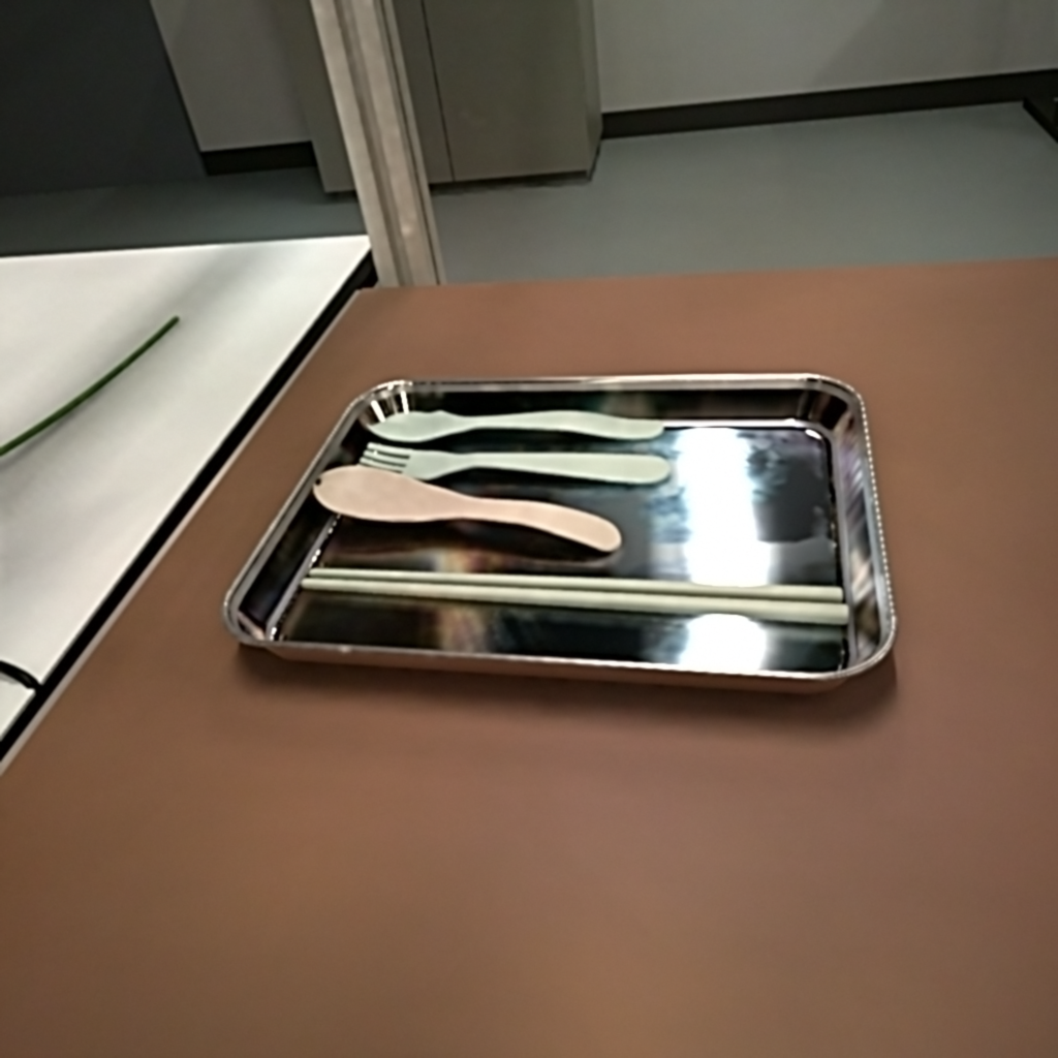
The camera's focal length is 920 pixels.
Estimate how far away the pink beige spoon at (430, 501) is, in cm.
44.3
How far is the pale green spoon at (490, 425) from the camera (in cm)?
47.9
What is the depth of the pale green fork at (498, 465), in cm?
45.6
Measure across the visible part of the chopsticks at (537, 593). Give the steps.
Real size: about 22.2 cm
Edge pixels: (305, 578), (848, 614)
Size in the image = sqrt((848 - 305)^2 + (614 - 578)^2) = 544 px
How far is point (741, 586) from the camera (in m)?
0.355
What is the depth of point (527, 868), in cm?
28.3
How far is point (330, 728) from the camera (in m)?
0.338
